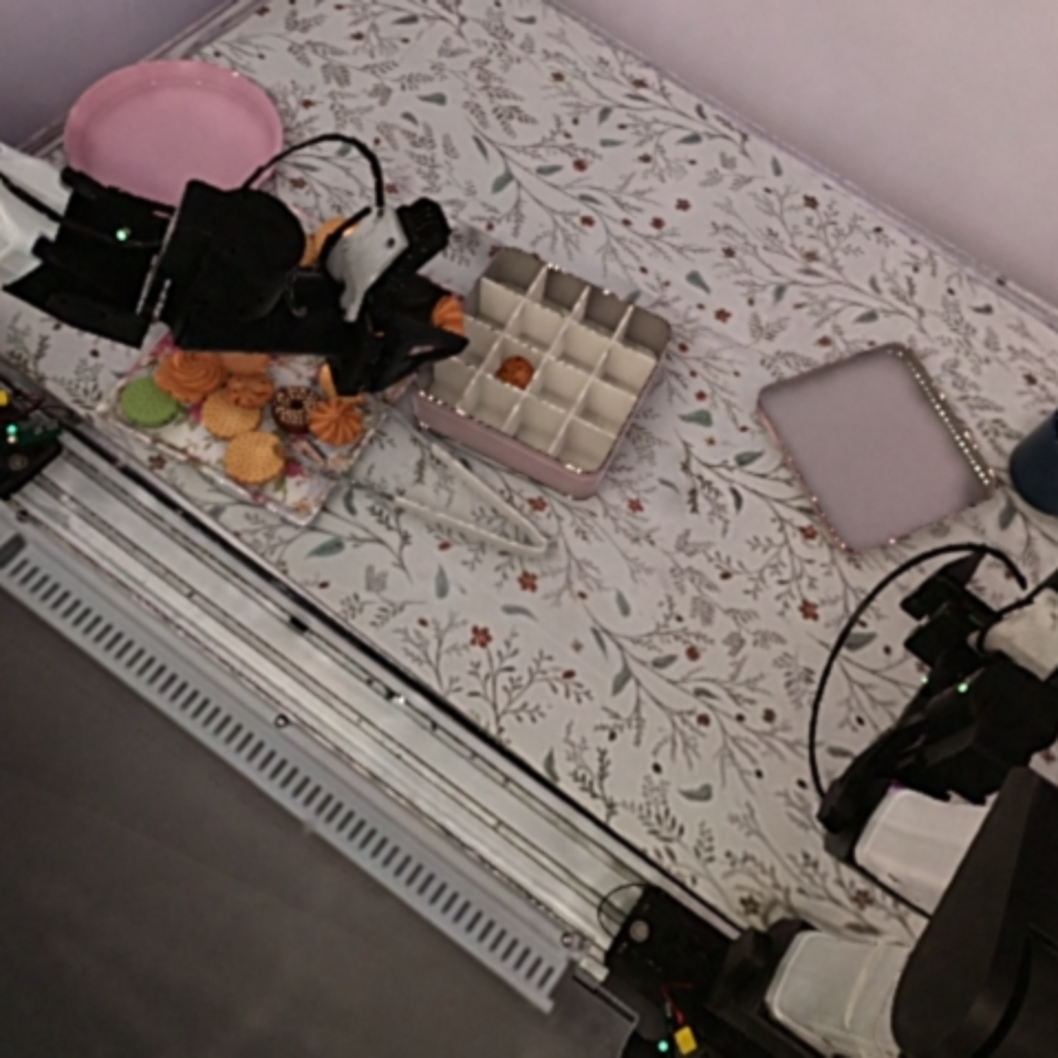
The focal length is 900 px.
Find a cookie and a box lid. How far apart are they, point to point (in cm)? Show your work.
Cookie: at (212, 417), depth ~ 78.1 cm
Box lid: at (884, 452), depth ~ 88.1 cm
Difference across the image ~ 61.4 cm
Depth difference = 88.1 - 78.1 = 10.0 cm
Total distance = sqrt(difference across the image**2 + depth difference**2) = sqrt(61.4**2 + 10.0**2) = 62.2 cm
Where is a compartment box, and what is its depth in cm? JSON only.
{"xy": [574, 389], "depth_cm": 83.3}
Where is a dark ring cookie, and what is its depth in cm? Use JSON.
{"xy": [294, 415], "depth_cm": 78.3}
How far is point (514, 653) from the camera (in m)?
0.753
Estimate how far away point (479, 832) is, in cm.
69.6
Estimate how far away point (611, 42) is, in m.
1.069
